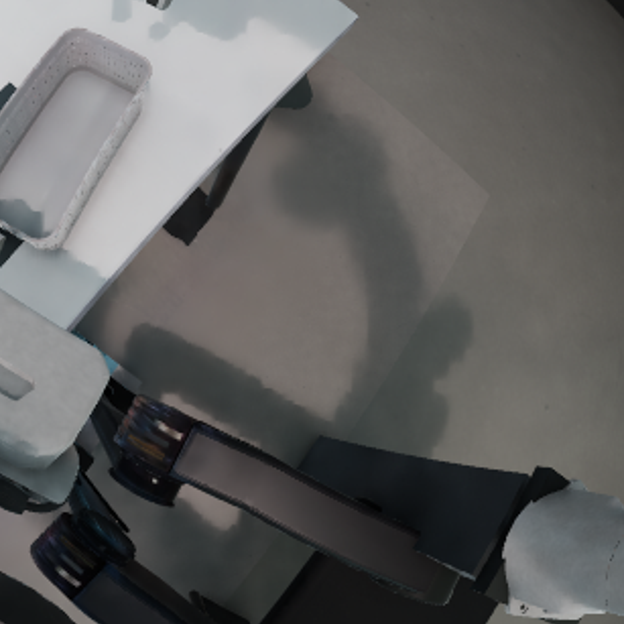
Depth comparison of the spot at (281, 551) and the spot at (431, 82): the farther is the spot at (431, 82).
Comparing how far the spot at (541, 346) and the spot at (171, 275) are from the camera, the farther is the spot at (541, 346).
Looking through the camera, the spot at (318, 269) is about 128 cm away.
